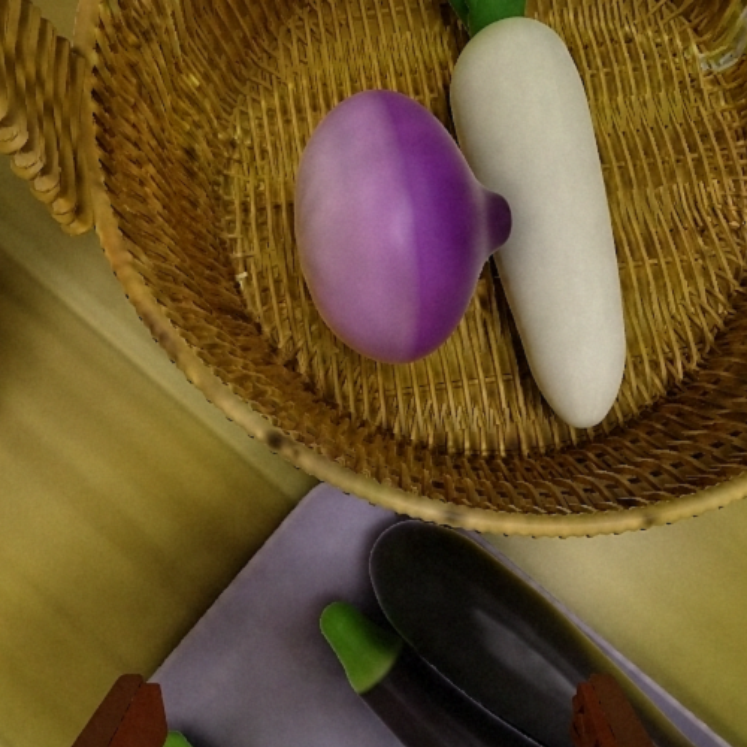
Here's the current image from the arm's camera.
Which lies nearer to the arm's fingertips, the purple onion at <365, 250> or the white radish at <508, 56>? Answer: The purple onion.
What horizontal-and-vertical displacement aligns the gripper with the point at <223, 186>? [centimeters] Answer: Left by 6.1 cm, up by 9.1 cm.
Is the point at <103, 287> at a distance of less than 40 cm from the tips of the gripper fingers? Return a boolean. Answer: True
